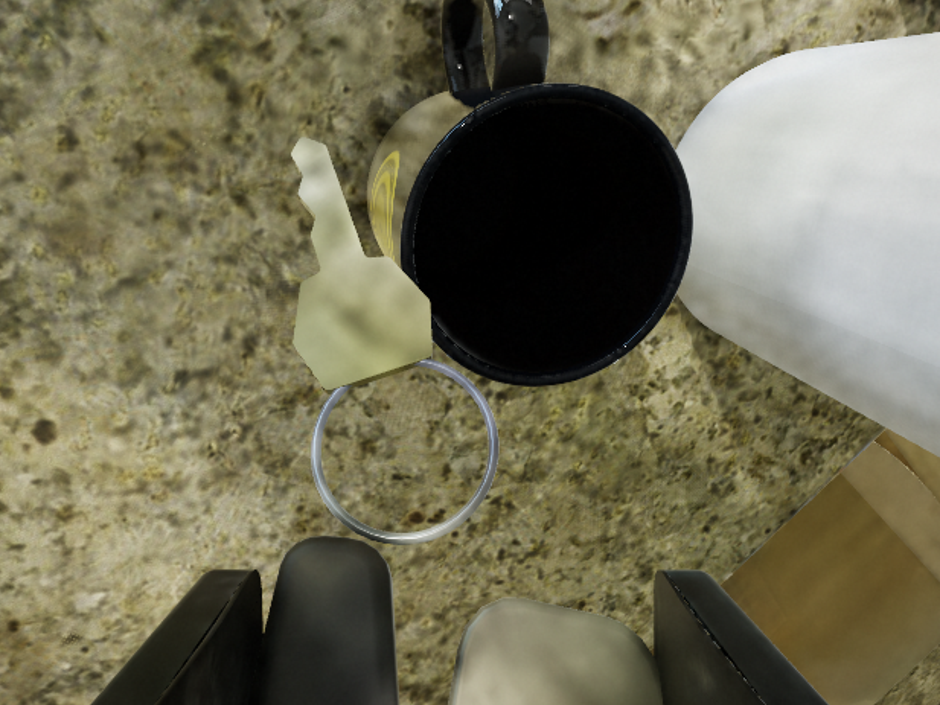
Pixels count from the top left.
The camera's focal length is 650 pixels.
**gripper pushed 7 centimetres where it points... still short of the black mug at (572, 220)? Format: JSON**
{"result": true}

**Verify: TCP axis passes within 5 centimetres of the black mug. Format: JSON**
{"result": false}

